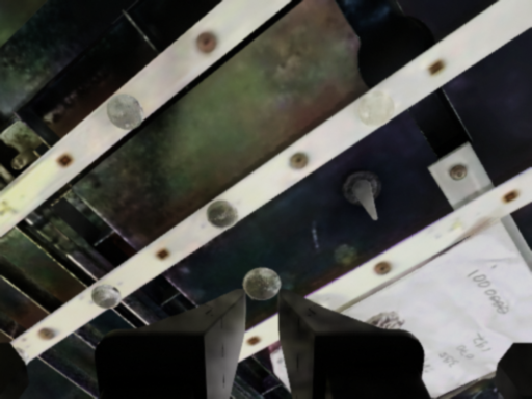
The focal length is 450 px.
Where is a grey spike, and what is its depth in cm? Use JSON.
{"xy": [360, 185], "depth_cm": 21.3}
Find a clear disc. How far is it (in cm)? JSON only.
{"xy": [259, 283], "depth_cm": 18.2}
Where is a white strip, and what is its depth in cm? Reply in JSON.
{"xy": [27, 188], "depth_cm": 21.4}
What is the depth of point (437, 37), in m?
0.187
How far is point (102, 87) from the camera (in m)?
0.209
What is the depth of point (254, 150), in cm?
20.9
